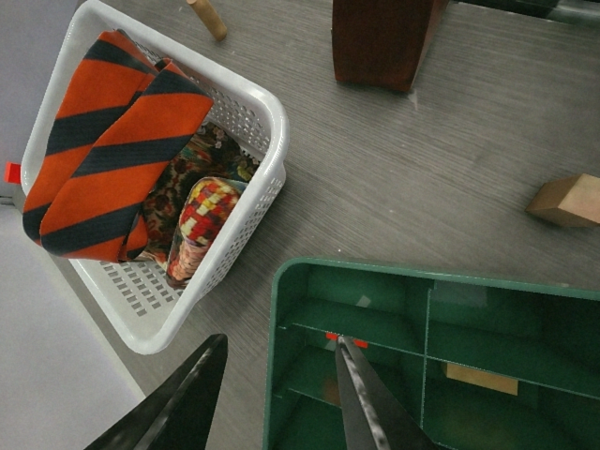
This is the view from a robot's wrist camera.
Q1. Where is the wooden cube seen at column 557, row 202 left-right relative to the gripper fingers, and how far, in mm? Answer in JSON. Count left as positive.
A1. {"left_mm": -209}

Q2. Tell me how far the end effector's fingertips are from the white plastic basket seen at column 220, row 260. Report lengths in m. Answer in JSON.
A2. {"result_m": 0.094}

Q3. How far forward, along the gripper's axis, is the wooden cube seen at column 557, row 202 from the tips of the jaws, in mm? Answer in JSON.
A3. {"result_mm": 64}

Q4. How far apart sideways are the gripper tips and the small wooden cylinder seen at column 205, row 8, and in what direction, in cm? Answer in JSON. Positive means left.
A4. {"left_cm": 12.0}

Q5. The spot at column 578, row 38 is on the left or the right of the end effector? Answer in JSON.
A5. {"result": "right"}

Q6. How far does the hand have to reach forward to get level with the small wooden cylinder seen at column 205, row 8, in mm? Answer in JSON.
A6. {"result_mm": 178}

